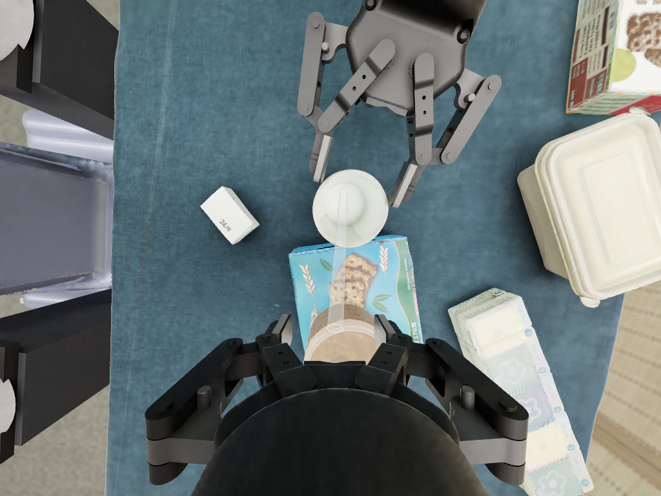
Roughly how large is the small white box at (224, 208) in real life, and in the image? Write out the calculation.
Physical size ≈ 6.1 cm
Edge pixels: (213, 194), (246, 235)
Apparent size = sqrt((246 - 213)^2 + (235 - 194)^2) = 53 px
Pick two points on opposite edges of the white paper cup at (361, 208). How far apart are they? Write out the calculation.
Physical size ≈ 7.1 cm
Edge pixels: (312, 208), (388, 208)
Apparent size = 388 - 312 = 76 px
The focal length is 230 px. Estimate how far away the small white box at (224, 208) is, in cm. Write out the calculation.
Depth = focal length * physical size / apparent size = 230 * 6.1 / 53 = 26.5 cm
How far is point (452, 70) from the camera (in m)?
0.15
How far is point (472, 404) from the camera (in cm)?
9.0
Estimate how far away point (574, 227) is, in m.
0.24
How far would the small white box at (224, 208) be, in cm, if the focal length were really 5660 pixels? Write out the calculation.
Depth = focal length * physical size / apparent size = 5660 * 6.1 / 53 = 651.4 cm
